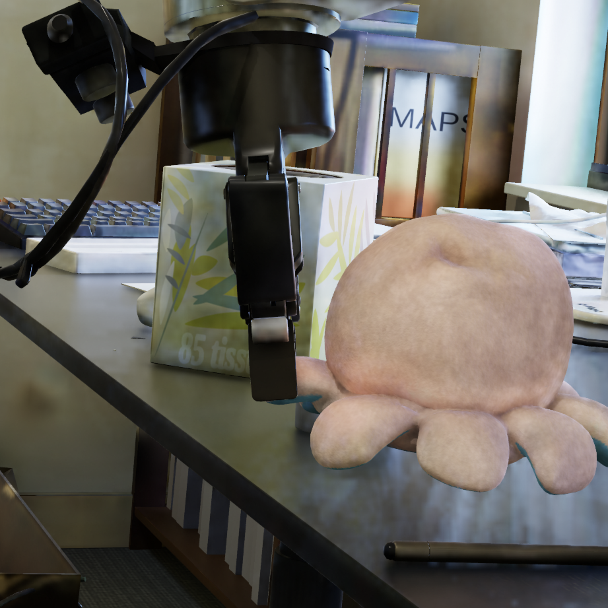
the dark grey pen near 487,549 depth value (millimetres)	798
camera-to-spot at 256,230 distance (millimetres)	834
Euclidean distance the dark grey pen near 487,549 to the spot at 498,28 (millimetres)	1990
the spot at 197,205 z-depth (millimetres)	1178
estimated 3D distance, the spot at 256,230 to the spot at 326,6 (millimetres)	116
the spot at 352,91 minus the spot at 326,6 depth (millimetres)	1693
